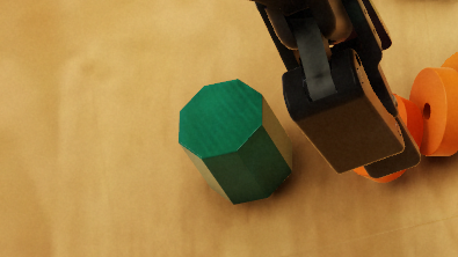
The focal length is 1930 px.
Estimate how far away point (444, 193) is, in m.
0.79
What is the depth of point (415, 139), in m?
0.79
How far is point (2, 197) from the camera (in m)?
0.86
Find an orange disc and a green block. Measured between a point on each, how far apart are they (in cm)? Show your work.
Orange disc: pixel (448, 86), depth ≈ 78.2 cm
Green block: pixel (249, 158), depth ≈ 79.6 cm
Offset in the image plane ≈ 8.7 cm
Depth offset = 79.6 − 78.2 = 1.4 cm
Straight-line distance = √(offset in the image plane² + depth offset²) = √(8.7² + 1.4²) = 8.8 cm
